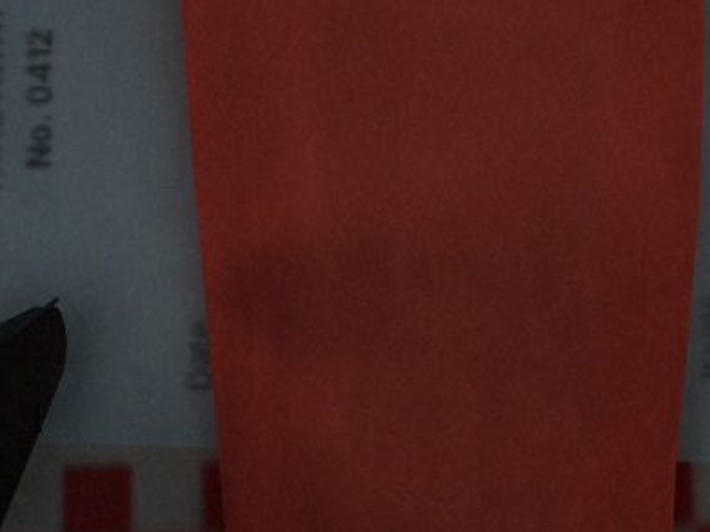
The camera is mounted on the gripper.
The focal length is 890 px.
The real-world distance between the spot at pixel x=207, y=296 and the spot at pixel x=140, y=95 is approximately 2.6 cm.
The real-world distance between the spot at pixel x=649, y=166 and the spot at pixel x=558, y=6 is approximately 2.1 cm.
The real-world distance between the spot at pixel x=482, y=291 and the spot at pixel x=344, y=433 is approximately 2.2 cm.
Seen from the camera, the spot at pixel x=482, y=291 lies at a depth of 9.8 cm.
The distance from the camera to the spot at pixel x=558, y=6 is 10.1 cm.
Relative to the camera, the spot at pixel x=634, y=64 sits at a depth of 10.1 cm.
